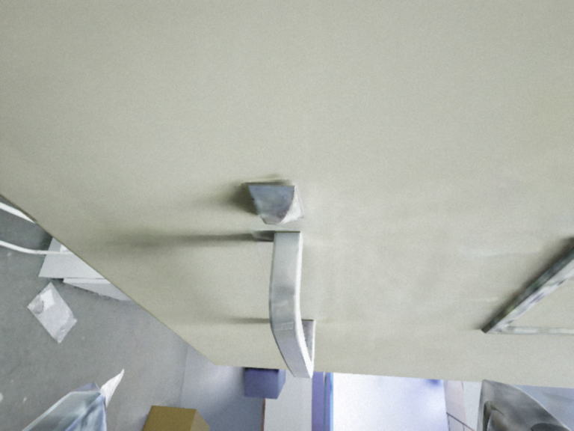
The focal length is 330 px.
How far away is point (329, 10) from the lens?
54mm

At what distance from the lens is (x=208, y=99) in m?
0.070

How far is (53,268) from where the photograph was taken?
1274 mm

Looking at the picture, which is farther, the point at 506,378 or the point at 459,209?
the point at 506,378

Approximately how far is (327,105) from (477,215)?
2.27 inches

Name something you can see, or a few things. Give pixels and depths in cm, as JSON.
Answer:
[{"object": "plastic bag", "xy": [53, 321], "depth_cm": 133.1}]

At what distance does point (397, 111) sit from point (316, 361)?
0.228m

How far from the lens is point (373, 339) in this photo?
0.196 m

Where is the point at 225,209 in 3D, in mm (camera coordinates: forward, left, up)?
(102, 19, 2)

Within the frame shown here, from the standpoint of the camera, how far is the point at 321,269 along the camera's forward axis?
0.129 m

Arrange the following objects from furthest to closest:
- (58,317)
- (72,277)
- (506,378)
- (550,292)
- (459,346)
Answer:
(58,317), (72,277), (506,378), (459,346), (550,292)

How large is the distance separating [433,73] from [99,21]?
2.45 inches

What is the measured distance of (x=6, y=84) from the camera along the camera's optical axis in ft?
0.235

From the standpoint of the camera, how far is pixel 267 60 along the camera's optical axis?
2.45 inches

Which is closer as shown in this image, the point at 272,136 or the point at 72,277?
the point at 272,136

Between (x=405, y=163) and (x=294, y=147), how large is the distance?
2.8 centimetres

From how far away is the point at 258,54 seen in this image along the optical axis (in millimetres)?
61

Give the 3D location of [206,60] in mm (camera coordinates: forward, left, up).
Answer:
(63, 16, 30)
